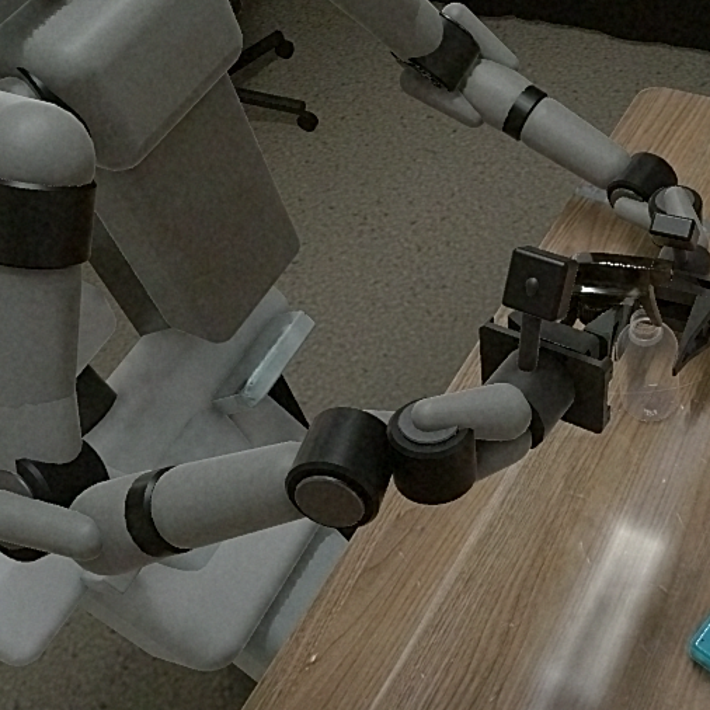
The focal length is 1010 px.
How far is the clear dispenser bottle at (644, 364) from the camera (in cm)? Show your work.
True span ~ 5.5 cm
Edges: (617, 366), (674, 363)
Span in pixels = sqrt((674 - 617)**2 + (366 - 363)**2) = 57 px
Distance = focal length * true span / span in pixels = 1010 * 5.5 / 57 = 97.5 cm
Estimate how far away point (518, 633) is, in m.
0.93
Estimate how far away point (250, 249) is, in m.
1.09
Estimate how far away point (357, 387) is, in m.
2.22
